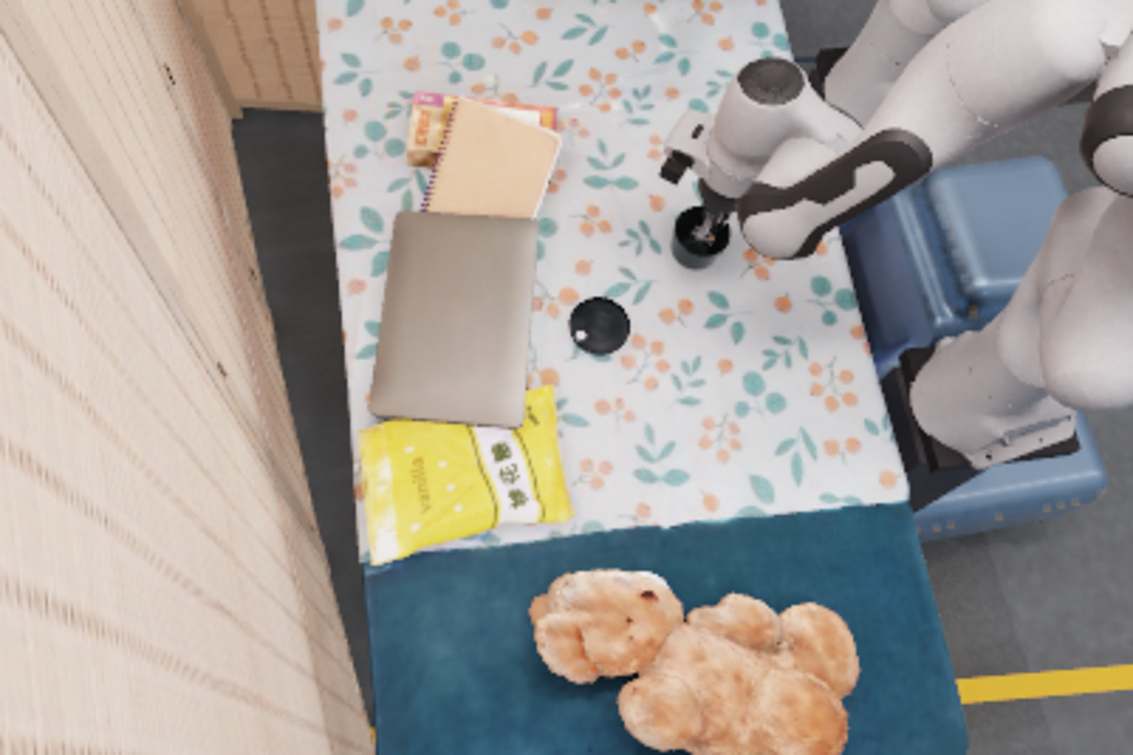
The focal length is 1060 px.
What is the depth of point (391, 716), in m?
1.260
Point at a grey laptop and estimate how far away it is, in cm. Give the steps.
Location: (467, 287)
Endpoints: (381, 311), (531, 324)
Apparent span = √((531 − 381)² + (324 − 311)²) = 151 px
Physical span ≈ 19.8 cm
Depth = focal length × physical span ÷ apparent span = 1060 × 19.8 ÷ 151 = 139.0 cm
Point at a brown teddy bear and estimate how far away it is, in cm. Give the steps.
Location: (733, 694)
Endpoints: (537, 642), (841, 698)
Apparent span = √((841 − 537)² + (698 − 642)²) = 309 px
Physical span ≈ 34.4 cm
Depth = focal length × physical span ÷ apparent span = 1060 × 34.4 ÷ 309 = 118.0 cm
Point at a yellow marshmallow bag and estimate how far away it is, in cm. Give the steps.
Location: (473, 490)
Endpoints: (364, 497), (559, 453)
Apparent span = √((559 − 364)² + (497 − 453)²) = 200 px
Physical span ≈ 25.2 cm
Depth = focal length × physical span ÷ apparent span = 1060 × 25.2 ÷ 200 = 133.6 cm
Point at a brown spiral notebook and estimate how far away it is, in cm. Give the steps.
Location: (498, 176)
Endpoints: (438, 152), (544, 188)
Apparent span = √((544 − 438)² + (188 − 152)²) = 112 px
Physical span ≈ 15.6 cm
Depth = focal length × physical span ÷ apparent span = 1060 × 15.6 ÷ 112 = 147.6 cm
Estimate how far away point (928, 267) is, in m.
1.588
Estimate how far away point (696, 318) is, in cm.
147.9
